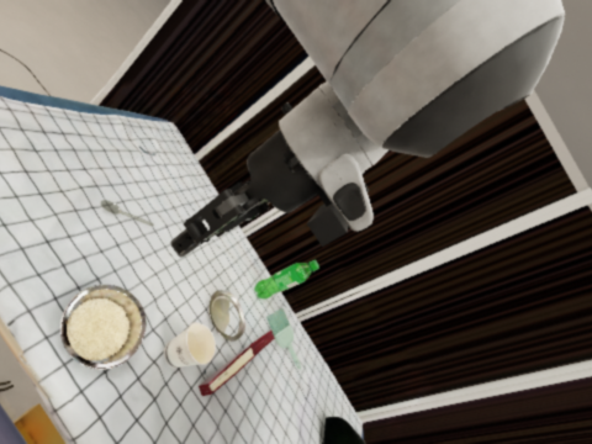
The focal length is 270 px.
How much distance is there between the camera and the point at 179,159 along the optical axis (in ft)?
2.85

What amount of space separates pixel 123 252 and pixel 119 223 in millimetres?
70

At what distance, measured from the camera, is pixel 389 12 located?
119 millimetres

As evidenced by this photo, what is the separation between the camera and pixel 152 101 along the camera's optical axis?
1030 mm

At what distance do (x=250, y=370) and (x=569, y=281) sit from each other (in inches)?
43.40

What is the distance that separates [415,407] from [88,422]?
124.8 cm

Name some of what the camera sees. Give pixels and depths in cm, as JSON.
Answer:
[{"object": "green plastic bottle", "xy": [289, 279], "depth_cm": 82.1}, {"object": "steel bowl", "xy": [84, 296], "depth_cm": 39.1}, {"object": "white paper cup", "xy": [181, 354], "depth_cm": 46.7}, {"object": "round metal dish", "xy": [220, 305], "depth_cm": 70.0}]

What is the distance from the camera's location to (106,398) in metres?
0.38

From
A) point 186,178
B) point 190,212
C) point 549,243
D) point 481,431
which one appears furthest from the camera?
point 481,431

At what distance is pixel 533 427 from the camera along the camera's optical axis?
113.7 centimetres

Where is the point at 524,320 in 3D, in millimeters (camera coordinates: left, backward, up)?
(-805, -1061, -352)

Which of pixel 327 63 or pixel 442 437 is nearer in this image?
pixel 327 63

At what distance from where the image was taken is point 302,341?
3.211ft

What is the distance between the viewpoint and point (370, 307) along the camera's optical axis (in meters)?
1.21

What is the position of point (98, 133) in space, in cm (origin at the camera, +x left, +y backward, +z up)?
(51.1, -62.2, 22.6)

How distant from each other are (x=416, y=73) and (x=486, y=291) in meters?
1.21

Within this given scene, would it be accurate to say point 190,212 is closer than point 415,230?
Yes

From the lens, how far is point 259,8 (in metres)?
0.90
